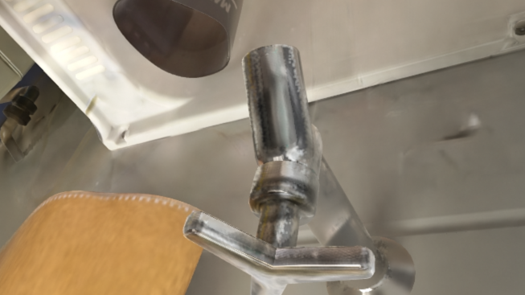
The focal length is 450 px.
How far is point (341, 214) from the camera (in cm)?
18.1
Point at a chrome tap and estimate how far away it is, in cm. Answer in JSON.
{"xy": [297, 194], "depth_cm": 14.6}
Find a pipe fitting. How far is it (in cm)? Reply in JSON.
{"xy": [25, 103], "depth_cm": 53.5}
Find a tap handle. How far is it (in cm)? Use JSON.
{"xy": [238, 250], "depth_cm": 13.0}
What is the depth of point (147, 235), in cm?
21.3
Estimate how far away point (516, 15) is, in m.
0.28
